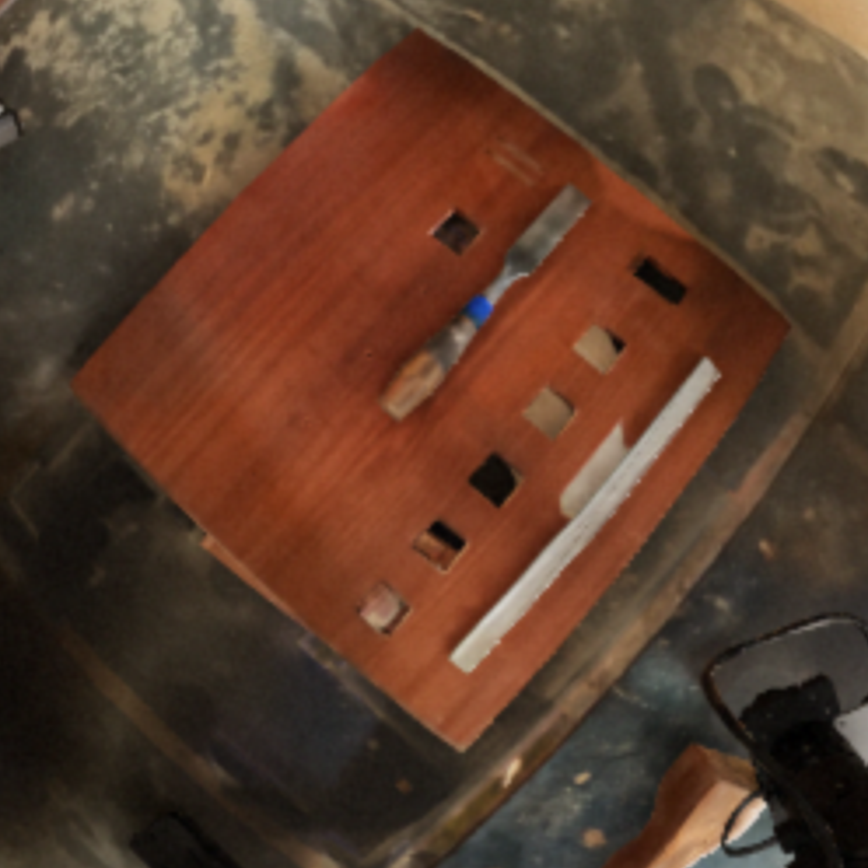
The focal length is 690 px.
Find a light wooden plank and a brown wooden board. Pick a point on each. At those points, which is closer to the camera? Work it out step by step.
Light wooden plank: pixel (817, 1), depth ≈ 67.7 cm
Brown wooden board: pixel (271, 383), depth ≈ 57.9 cm
Compare the depths: 57.9 < 67.7
Closer: brown wooden board
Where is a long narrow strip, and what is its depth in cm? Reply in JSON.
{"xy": [635, 460], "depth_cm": 55.9}
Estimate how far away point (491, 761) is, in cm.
53.8
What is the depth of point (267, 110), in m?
0.656
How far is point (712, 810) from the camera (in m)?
0.459
